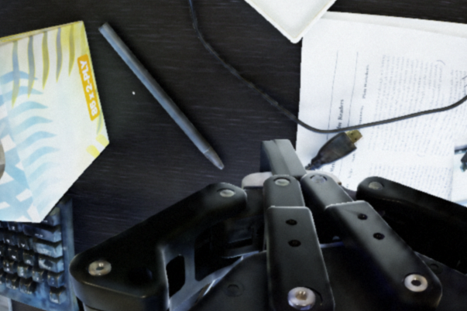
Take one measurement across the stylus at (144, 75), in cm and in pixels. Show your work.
Real size ~ 15.6 cm
Edge pixels: (101, 24), (222, 168)
Size in pixels = sqrt((222 - 101)**2 + (168 - 24)**2) = 188 px
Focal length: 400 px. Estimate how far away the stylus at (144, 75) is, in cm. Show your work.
Depth = focal length * real size / size in pixels = 400 * 15.6 / 188 = 33.2 cm
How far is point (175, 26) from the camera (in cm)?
30.9
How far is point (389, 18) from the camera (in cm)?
28.2
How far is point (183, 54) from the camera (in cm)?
31.5
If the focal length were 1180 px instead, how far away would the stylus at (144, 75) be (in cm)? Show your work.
Depth = focal length * real size / size in pixels = 1180 * 15.6 / 188 = 97.9 cm
